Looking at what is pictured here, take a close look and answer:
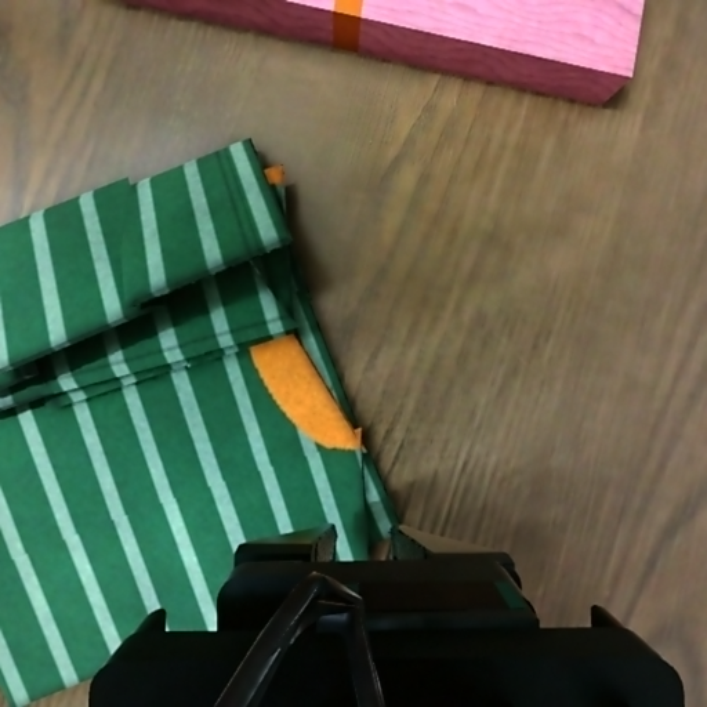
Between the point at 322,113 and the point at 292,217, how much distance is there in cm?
6.1

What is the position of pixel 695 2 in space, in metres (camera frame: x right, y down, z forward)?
(0.206, -0.212, 0.196)

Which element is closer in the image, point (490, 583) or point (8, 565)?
point (490, 583)

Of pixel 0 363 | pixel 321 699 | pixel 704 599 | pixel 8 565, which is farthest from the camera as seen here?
pixel 704 599

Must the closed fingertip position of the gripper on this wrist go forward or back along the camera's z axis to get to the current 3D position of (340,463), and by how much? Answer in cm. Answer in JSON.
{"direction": "forward", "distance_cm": 1.9}

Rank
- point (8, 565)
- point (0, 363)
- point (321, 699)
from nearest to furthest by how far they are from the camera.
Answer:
point (321, 699) < point (0, 363) < point (8, 565)

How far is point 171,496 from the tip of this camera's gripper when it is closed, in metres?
0.102

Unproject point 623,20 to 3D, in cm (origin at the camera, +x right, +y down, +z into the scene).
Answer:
(14.2, -17.6, 17.1)

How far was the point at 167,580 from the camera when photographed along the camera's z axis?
171 millimetres

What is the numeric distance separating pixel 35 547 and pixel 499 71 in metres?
0.354

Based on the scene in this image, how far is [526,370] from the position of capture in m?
0.192

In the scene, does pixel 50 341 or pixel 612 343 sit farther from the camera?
pixel 612 343

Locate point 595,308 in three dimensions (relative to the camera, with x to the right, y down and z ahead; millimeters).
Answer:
(144, -27, 194)

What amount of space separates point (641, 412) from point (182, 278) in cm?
26.2

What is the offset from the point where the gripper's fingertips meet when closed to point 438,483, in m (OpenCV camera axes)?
(0.045, -0.013, 0.033)

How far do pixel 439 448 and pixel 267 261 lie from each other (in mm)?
141

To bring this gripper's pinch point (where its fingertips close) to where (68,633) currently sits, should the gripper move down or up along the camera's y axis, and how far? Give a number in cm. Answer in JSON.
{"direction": "down", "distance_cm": 5.6}

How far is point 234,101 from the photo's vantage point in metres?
0.180

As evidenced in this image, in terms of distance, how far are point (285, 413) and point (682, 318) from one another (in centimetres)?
24.3

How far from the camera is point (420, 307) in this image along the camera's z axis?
0.187 meters

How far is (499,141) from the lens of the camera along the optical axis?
0.621ft

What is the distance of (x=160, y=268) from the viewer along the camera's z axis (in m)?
0.142

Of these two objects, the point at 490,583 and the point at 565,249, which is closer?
the point at 490,583

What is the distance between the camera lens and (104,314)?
14.4 centimetres

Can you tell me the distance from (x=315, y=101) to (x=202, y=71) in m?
0.063

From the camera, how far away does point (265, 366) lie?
0.173m

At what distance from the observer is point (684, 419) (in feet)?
0.650
